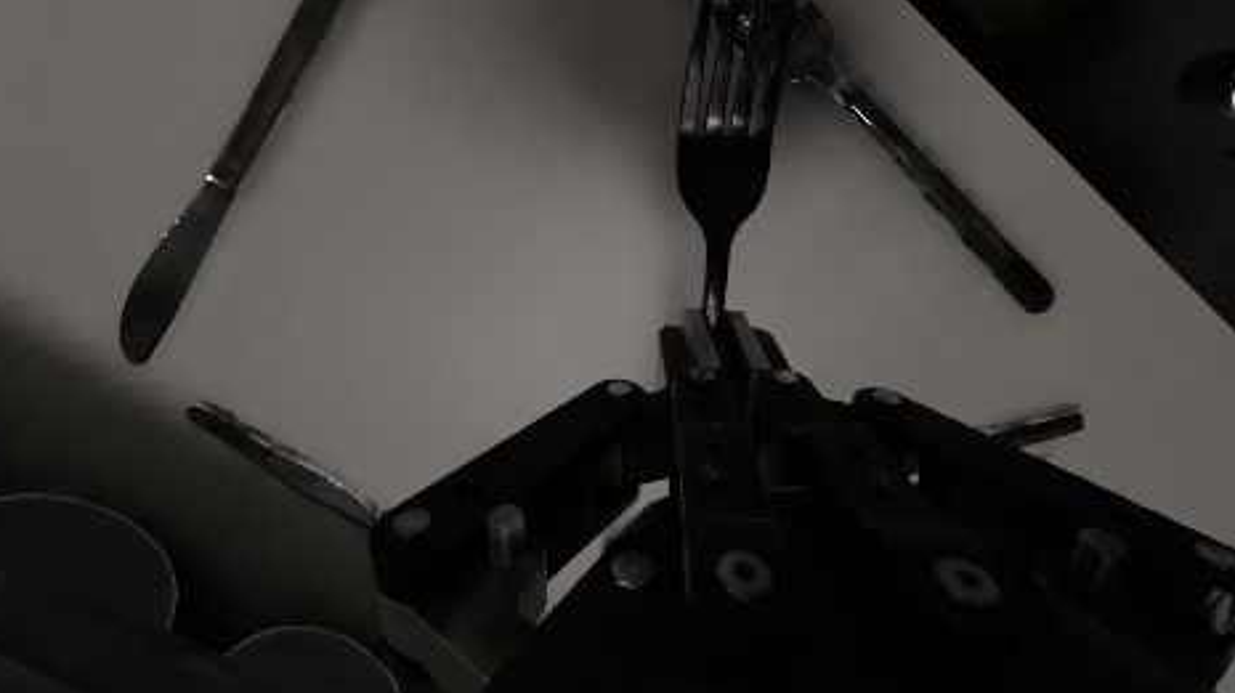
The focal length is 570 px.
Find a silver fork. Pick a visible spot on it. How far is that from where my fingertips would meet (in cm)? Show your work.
Where the fingertips would meet: at (709, 345), depth ≈ 16.7 cm
Silver fork: at (713, 179), depth ≈ 15.1 cm
Forward = object depth - fingertip depth = 15.1 - 16.7 = -1.6 cm
Right of the fingertips ≈ -0.1 cm
Down from the fingertips ≈ -4.5 cm
Total distance = sqrt(forward^2 + right^2 + down^2) = sqrt((-1.6)^2 + (-0.1)^2 + (-4.5)^2) = 4.8 cm
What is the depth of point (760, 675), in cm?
6.4
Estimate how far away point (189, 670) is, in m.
0.238
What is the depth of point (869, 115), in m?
0.188
